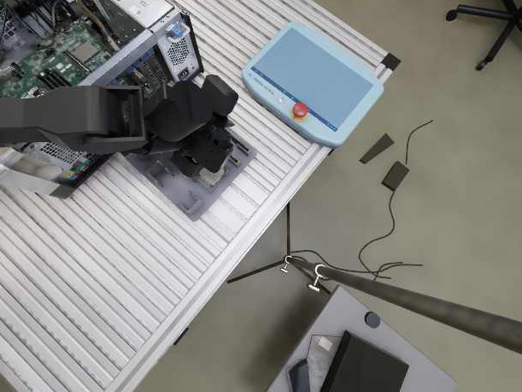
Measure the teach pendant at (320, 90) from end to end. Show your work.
Physical span ≈ 29.1 cm
Endpoints: (263, 47), (360, 120)
Span in the image = √((360 - 263)² + (120 - 47)²) = 121 px
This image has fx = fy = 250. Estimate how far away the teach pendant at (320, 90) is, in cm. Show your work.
Depth = focal length · physical span / span in the image = 250 · 29.1 / 121 = 60.1 cm
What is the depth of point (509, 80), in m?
1.47
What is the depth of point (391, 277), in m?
1.18
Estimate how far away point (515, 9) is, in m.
1.43
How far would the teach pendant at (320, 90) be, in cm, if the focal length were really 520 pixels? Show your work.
Depth = focal length · physical span / span in the image = 520 · 29.1 / 121 = 125.1 cm
